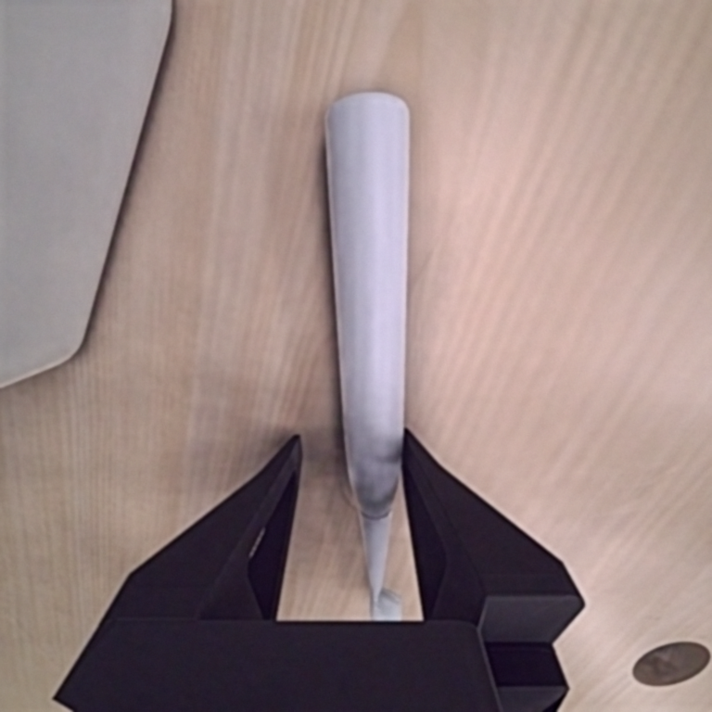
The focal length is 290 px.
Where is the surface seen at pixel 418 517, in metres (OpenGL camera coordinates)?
(0.024, -0.061, -0.108)

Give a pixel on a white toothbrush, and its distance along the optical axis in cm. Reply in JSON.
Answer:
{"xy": [375, 170], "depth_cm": 7.7}

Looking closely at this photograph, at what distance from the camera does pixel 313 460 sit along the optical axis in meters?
0.14

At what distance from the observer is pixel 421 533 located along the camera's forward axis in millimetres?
105

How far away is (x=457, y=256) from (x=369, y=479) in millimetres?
92

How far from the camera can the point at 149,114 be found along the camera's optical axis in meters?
0.09

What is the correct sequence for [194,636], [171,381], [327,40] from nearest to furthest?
[194,636]
[327,40]
[171,381]

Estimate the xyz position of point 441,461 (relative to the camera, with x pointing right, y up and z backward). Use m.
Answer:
(0.041, -0.051, -0.138)

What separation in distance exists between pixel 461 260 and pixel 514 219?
0.02 metres

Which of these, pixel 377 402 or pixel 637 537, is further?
pixel 637 537

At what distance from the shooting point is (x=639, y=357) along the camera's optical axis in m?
0.12

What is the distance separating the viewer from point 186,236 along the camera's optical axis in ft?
0.34

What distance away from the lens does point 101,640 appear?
0.05m

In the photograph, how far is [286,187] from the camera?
0.10 meters

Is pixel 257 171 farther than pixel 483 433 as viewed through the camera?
No

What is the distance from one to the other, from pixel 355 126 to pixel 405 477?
0.12 meters

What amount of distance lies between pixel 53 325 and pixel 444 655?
137 mm

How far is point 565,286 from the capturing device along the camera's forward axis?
11.2 cm
